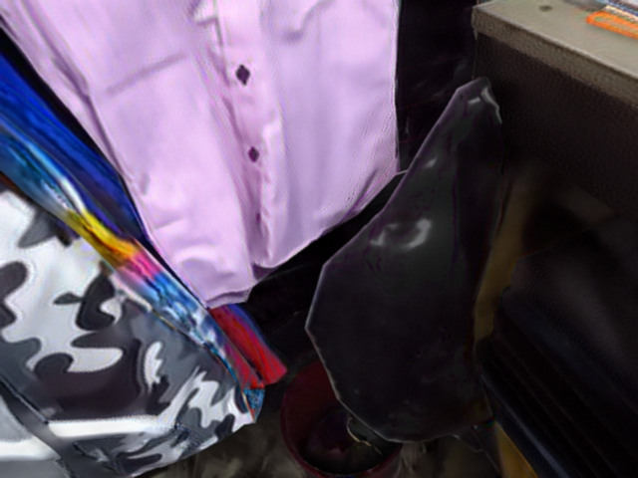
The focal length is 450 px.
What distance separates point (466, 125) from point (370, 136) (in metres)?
0.222

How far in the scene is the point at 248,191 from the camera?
0.501m

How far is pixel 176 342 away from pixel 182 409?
0.380ft

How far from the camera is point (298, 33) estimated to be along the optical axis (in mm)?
458

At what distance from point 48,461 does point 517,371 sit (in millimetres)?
522

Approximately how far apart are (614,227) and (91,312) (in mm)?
541

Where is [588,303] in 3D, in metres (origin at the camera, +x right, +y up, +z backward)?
(0.261, -0.062, -0.435)

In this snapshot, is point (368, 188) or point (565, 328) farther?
point (368, 188)

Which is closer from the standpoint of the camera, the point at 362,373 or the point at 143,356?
the point at 143,356

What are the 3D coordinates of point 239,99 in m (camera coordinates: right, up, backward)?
(-0.078, 0.139, -0.446)

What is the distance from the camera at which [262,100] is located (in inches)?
17.99

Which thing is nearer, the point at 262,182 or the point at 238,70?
the point at 238,70

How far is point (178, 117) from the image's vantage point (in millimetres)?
414

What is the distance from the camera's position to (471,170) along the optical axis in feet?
1.277

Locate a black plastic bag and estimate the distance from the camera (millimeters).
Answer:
(395, 376), 503 millimeters

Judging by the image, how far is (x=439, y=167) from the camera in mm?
387

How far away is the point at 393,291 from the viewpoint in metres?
0.442

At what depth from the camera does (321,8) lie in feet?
1.539
